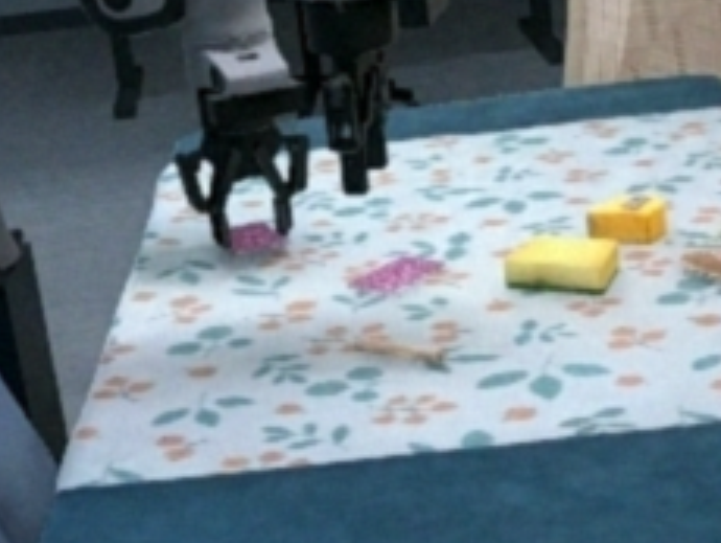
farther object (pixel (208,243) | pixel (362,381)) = Pixel (208,243)
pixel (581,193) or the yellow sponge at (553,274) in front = The yellow sponge at (553,274)
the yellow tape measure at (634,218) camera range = 1.68 meters
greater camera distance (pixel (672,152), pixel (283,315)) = Pixel (672,152)
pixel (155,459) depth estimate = 1.36 meters
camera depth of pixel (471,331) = 1.53 meters
